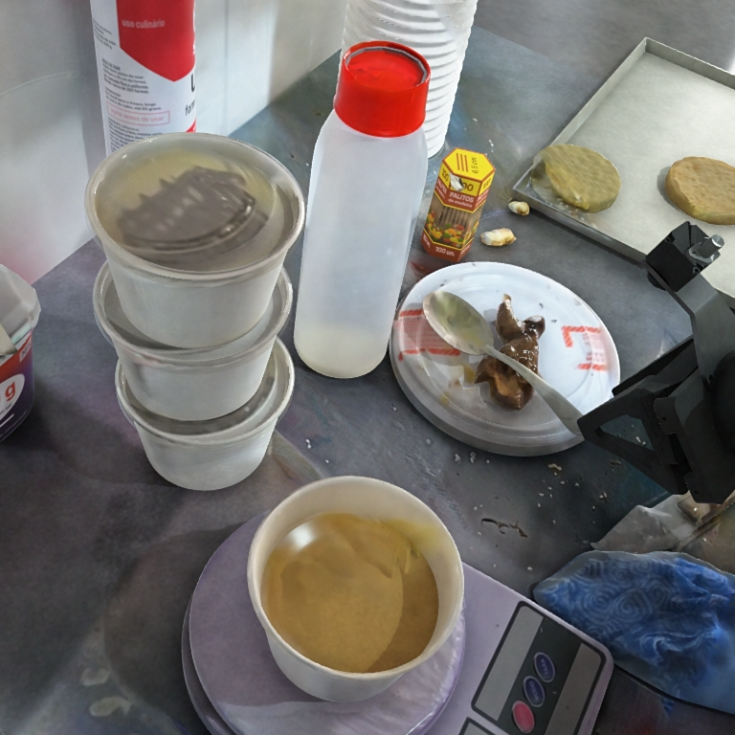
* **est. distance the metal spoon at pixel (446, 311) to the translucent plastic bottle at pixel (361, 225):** 153 mm
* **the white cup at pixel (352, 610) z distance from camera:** 435 mm
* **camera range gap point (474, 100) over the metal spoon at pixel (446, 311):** 215 mm
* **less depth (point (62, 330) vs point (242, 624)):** point (242, 624)
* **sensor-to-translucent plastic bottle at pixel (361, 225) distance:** 505 mm
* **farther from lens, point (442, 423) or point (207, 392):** point (442, 423)
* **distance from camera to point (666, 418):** 456 mm
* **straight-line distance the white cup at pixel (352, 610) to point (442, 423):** 187 mm
